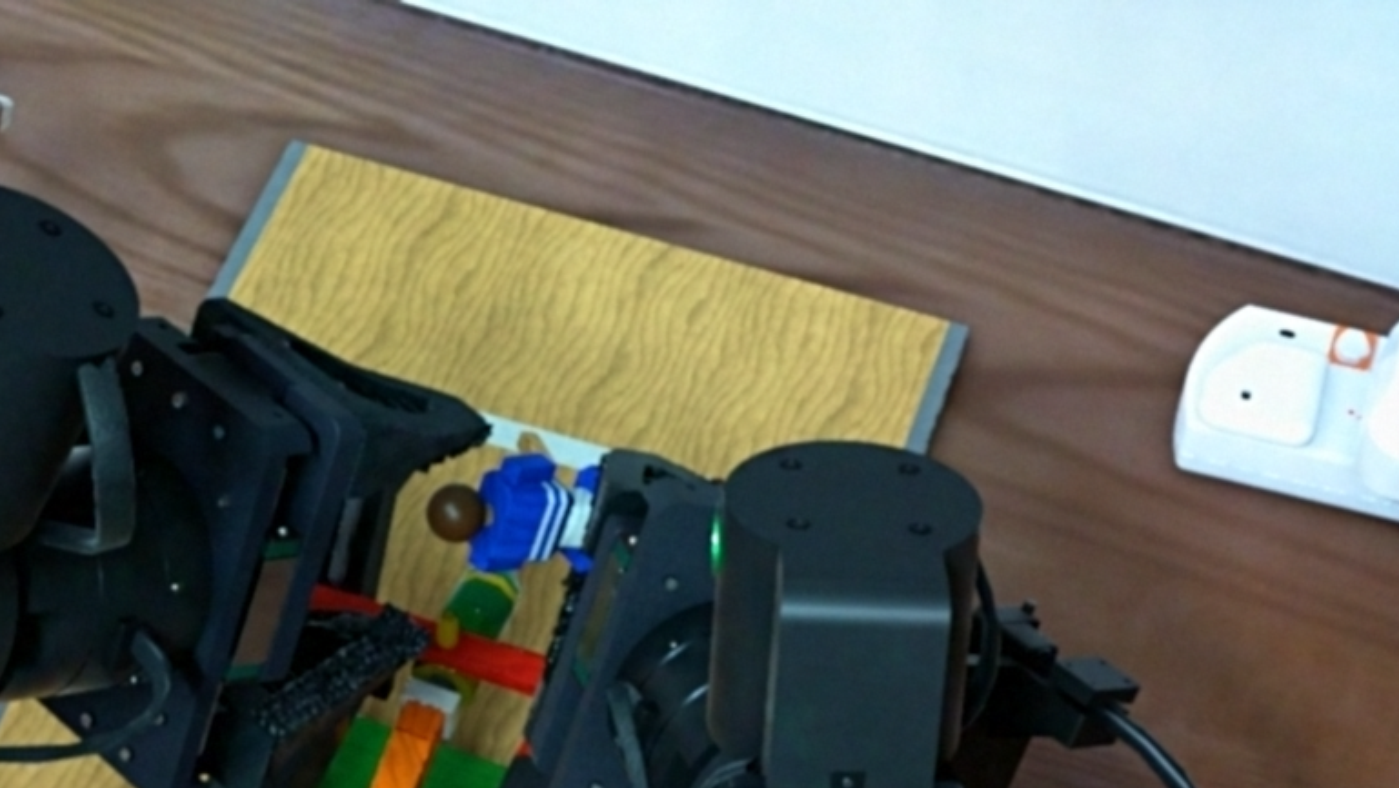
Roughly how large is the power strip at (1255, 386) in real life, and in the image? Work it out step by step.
Physical size: about 4.0 cm
Edges: (1204, 375), (1322, 402)
Size in pixels = sqrt((1322 - 1204)^2 + (402 - 375)^2) = 121 px
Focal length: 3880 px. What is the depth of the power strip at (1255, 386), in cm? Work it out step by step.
Distance from the camera = focal length * physical size / size in pixels = 3880 * 4.0 / 121 = 128.3 cm
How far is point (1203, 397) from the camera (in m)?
1.309
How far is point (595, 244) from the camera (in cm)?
137.6
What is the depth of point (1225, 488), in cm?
132.5
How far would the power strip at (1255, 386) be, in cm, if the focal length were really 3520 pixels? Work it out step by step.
Distance from the camera = focal length * physical size / size in pixels = 3520 * 4.0 / 121 = 116.4 cm
